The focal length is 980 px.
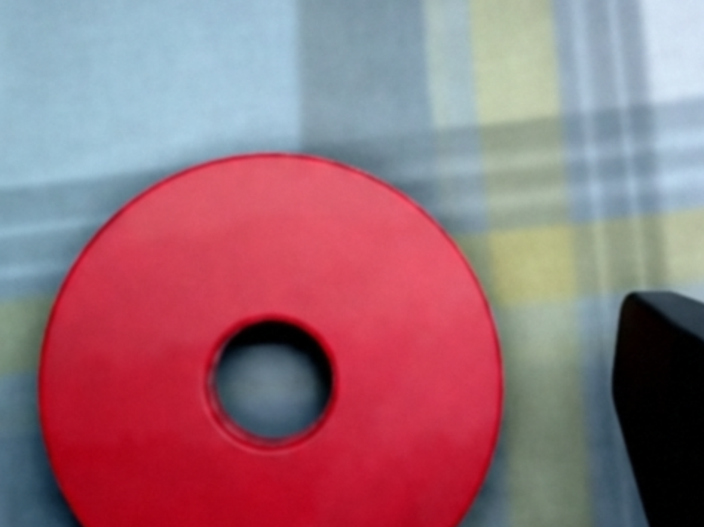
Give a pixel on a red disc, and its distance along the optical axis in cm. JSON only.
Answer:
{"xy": [367, 276], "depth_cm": 9.3}

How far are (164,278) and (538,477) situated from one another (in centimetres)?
4.3

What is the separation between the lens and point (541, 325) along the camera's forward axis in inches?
4.00

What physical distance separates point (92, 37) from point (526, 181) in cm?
4.8

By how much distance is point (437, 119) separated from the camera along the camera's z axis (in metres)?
0.102

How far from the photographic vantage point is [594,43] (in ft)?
0.339

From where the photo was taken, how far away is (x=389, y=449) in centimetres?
9.2

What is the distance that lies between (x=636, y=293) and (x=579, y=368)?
20 mm

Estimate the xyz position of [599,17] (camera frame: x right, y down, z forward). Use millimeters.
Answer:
(26, -26, 103)

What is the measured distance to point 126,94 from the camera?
0.102m

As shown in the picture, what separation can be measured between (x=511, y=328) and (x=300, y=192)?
26 millimetres

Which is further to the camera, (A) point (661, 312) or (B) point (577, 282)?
(B) point (577, 282)

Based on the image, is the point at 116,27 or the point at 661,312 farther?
the point at 116,27

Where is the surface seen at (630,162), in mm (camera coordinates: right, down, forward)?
(29, -10, 103)

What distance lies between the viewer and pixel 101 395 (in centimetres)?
9.2

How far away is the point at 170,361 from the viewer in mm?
92

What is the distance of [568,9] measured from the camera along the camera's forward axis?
103 millimetres
